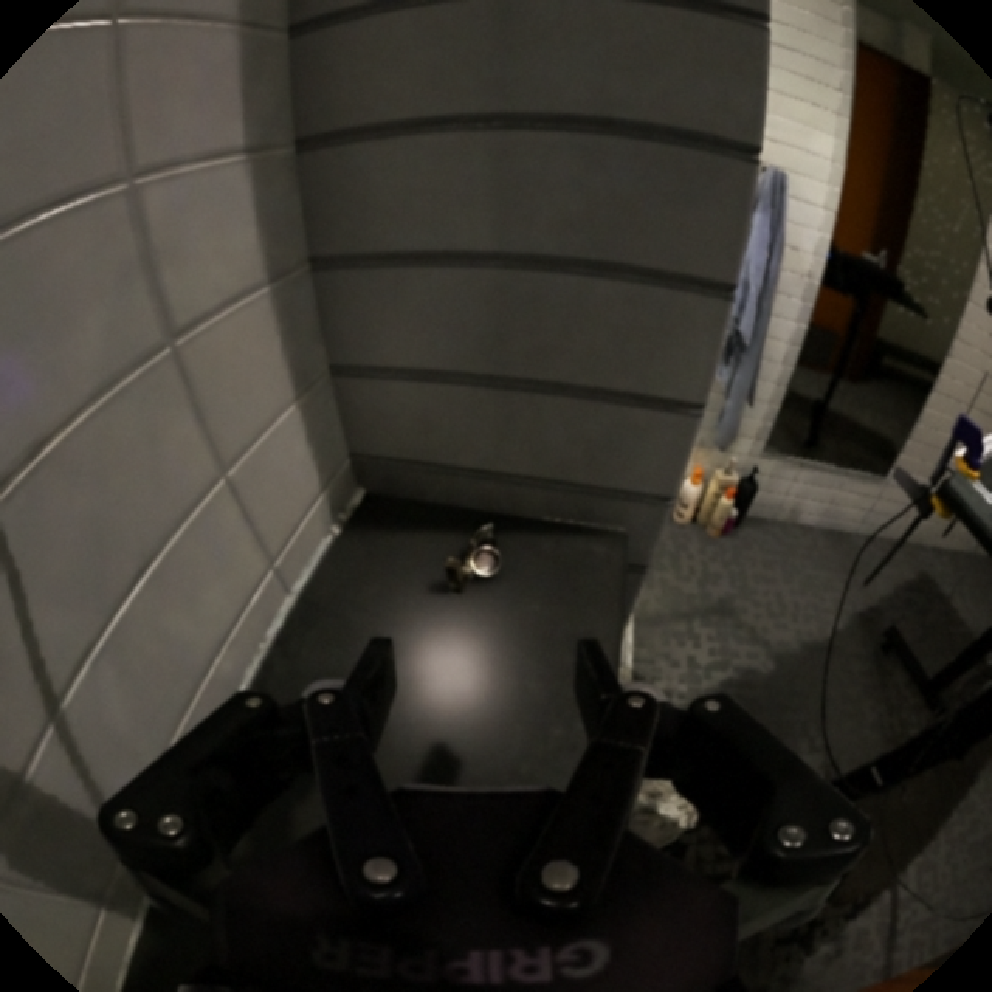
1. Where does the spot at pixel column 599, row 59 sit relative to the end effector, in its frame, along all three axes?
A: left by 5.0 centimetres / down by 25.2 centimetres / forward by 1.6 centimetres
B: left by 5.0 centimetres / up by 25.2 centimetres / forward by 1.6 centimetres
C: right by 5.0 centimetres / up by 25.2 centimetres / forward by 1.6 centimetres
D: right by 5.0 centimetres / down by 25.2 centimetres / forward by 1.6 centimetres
C
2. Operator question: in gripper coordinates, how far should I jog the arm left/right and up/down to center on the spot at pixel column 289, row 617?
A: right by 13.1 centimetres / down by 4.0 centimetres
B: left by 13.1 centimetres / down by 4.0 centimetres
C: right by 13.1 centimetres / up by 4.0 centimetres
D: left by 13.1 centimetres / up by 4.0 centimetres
B
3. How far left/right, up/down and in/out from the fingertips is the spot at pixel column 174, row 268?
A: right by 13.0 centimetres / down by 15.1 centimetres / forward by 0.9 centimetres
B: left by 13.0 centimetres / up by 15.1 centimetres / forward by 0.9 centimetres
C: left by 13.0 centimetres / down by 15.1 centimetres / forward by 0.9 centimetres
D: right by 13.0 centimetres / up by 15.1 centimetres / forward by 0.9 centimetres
B
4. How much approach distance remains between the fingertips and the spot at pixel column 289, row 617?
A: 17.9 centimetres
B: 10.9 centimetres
B
